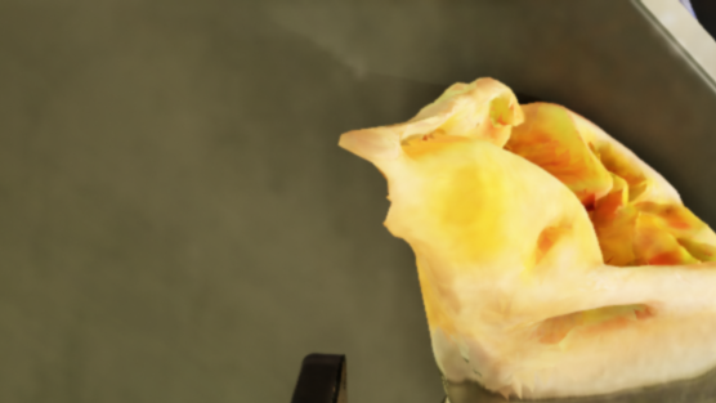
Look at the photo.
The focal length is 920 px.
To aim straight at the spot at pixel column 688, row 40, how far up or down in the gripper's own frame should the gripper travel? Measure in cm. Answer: Moving 5.9 cm up aligns it.
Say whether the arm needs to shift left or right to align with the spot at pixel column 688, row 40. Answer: I'd say right.
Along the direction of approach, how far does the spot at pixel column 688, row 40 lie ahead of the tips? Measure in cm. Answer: Roughly 1.1 cm.
